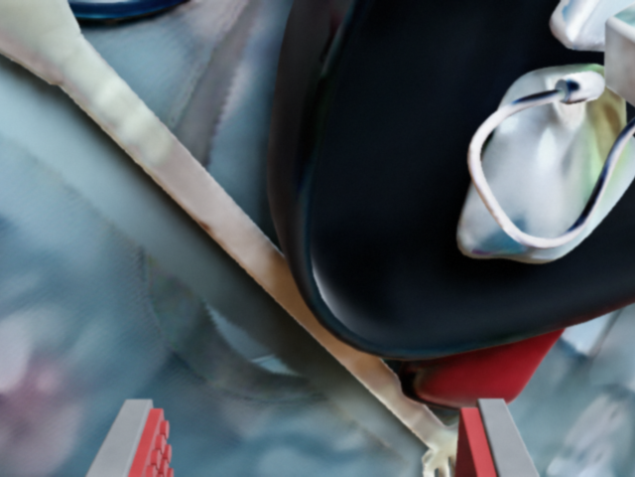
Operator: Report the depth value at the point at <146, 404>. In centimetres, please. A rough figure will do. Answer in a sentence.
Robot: From the lens, the point at <146, 404> is about 14 cm away.
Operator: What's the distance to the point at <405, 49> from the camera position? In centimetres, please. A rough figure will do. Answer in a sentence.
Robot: The point at <405, 49> lies at roughly 28 cm from the camera.
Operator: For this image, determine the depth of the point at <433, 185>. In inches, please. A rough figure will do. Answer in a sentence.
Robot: The camera is separated from the point at <433, 185> by 13 in.
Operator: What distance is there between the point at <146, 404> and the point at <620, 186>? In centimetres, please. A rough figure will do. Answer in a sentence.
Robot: Taking depth into account, the point at <146, 404> and the point at <620, 186> are 25 cm apart.
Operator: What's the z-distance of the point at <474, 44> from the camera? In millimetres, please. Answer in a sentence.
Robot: The camera is separated from the point at <474, 44> by 289 mm.
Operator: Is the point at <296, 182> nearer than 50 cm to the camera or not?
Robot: yes
